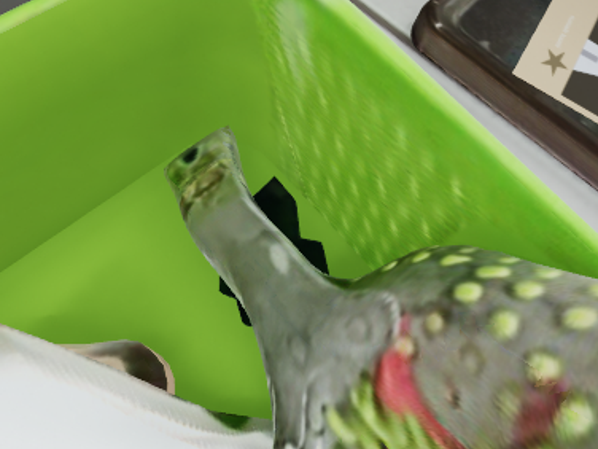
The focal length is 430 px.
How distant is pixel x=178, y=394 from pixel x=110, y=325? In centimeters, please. 2.2
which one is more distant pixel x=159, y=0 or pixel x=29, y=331 pixel x=29, y=331
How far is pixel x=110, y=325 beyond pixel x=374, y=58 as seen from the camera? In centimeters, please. 3.6
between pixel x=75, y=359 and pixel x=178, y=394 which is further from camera pixel x=178, y=394
